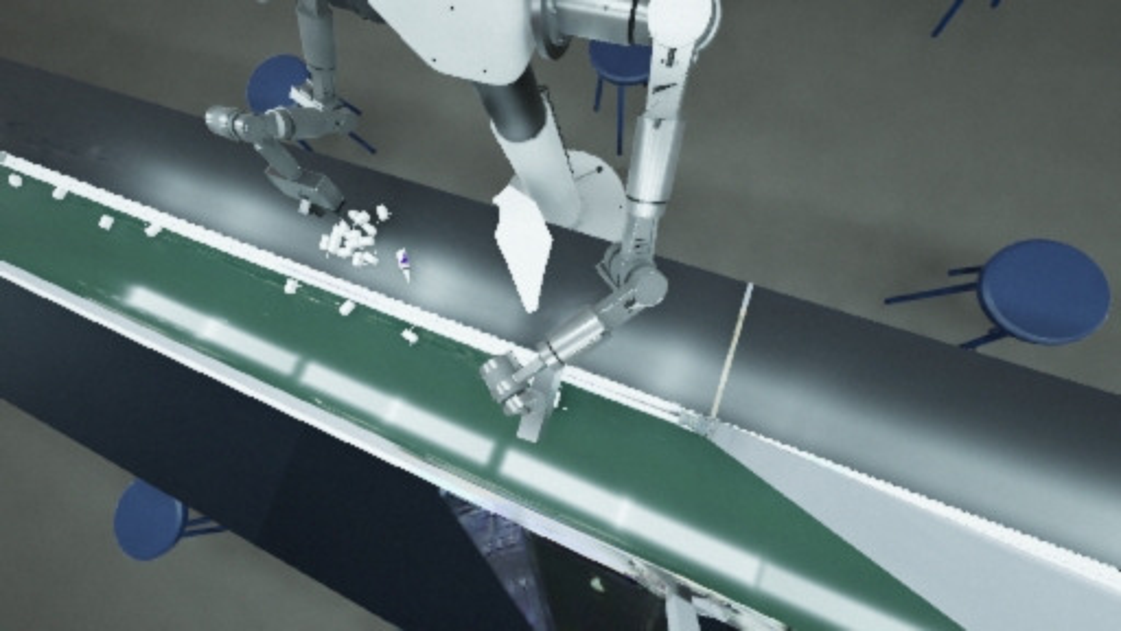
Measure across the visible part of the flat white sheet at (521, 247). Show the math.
True size ≈ 13.6 cm
Edges: (503, 255), (549, 236)
Apparent size = √((549 − 503)² + (255 − 236)²) = 50 px
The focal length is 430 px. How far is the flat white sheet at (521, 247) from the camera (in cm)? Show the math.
Depth = focal length × true size / apparent size = 430 × 13.6 / 50 = 117.0 cm
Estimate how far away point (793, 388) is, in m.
1.02
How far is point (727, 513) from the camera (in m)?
1.00
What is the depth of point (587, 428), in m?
1.08
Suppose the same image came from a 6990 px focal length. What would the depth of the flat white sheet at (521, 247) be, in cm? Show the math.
Depth = focal length × true size / apparent size = 6990 × 13.6 / 50 = 1901.3 cm
